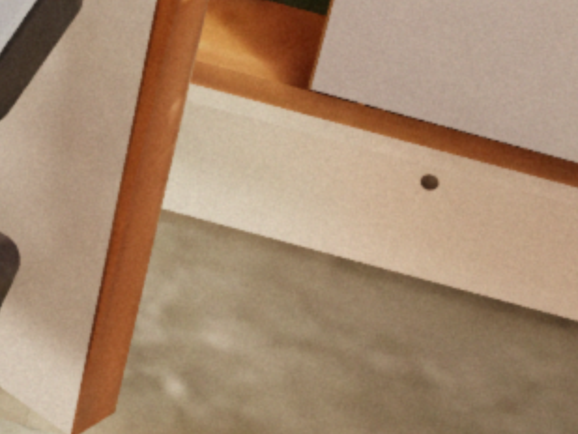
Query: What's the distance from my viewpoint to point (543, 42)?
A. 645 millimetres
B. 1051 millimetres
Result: B
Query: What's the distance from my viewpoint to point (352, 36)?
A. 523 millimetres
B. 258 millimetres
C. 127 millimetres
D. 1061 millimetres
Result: D
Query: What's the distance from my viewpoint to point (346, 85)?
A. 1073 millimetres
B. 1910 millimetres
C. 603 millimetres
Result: A
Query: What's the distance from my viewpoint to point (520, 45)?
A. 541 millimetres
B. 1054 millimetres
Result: B
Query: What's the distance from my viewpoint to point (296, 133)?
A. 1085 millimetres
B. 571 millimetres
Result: A
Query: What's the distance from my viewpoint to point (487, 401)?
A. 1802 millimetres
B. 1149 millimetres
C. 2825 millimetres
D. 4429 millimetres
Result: B
